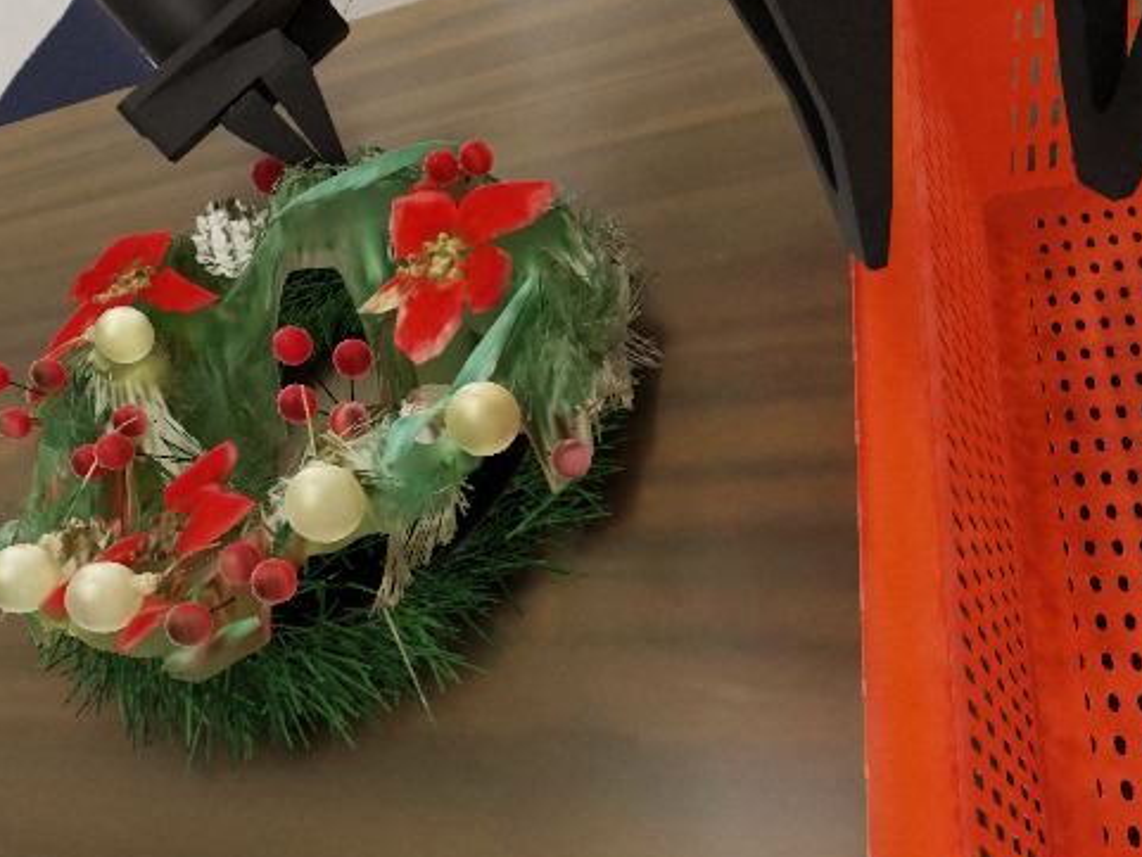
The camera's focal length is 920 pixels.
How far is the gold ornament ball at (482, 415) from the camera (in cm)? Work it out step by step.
Real size ≈ 2.4 cm
Edge pixels: (455, 443), (507, 391)
Size in pixels = sqrt((507 - 455)^2 + (443 - 391)^2) = 74 px
Depth = focal length * real size / size in pixels = 920 * 2.4 / 74 = 29.8 cm
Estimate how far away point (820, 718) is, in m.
0.284
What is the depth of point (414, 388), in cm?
35.0
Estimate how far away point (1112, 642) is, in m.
0.255
